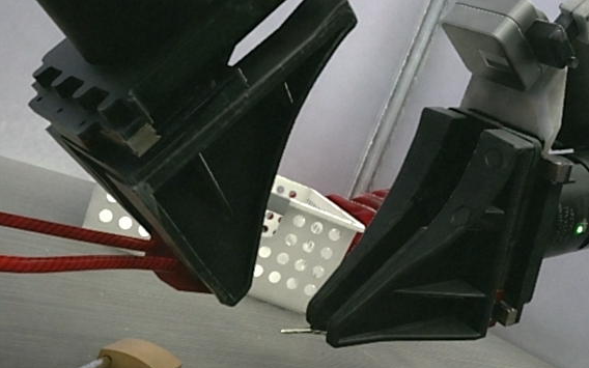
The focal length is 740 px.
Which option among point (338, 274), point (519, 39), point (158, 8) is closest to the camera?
point (158, 8)

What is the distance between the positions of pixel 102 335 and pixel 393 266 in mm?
151

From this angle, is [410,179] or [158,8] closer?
[158,8]

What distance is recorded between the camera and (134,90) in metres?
0.228

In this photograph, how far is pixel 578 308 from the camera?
32.72 inches

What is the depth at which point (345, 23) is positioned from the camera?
26.0 cm

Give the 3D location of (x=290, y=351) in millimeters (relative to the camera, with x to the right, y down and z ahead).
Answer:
(-2, 107, 478)

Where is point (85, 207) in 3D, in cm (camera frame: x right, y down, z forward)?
(-18.7, 2.1, 69.0)

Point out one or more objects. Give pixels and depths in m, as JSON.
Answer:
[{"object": "red cable lock", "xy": [158, 259], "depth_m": 0.280}, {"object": "brass padlock", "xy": [148, 361], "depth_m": 0.328}]

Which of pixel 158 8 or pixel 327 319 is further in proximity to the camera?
pixel 327 319

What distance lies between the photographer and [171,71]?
0.766ft

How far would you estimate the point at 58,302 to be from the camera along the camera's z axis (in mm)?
404

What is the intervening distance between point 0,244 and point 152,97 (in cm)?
28.1

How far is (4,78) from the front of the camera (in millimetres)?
806

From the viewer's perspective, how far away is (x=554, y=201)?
339mm

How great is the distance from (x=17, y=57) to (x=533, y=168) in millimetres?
635

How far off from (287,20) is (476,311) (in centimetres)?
17.2

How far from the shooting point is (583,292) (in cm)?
83.3
